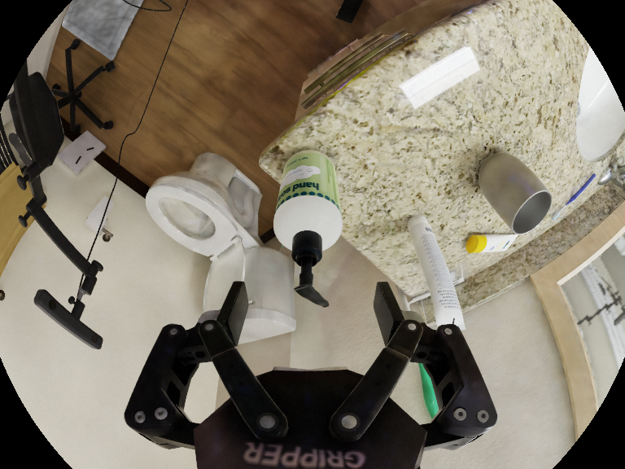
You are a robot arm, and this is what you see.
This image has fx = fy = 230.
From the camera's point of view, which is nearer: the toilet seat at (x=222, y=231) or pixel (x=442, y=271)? Pixel (x=442, y=271) is closest.
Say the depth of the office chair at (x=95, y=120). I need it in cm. 78.1 cm from the camera.
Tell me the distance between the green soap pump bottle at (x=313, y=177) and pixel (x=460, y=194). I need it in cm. Around 26.1 cm.
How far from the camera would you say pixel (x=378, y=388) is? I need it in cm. Somewhere near 6.6 cm.
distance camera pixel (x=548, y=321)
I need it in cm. About 30.1 cm.
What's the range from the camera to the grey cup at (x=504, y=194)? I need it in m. I'd estimate 0.226 m.
